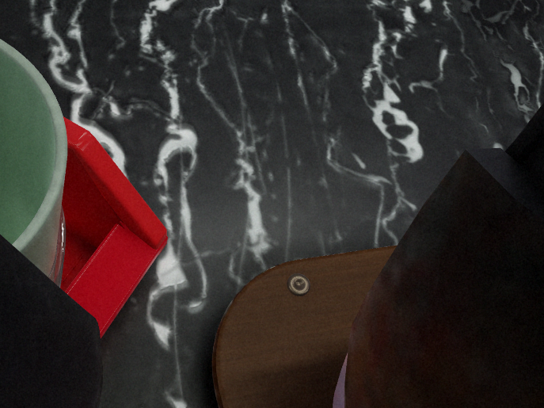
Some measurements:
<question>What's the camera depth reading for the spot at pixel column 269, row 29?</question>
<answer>395 millimetres, roughly.</answer>
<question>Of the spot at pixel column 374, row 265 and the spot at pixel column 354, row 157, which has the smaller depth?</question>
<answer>The spot at pixel column 374, row 265, it seems.</answer>
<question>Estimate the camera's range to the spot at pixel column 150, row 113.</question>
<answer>Maybe 348 millimetres.</answer>
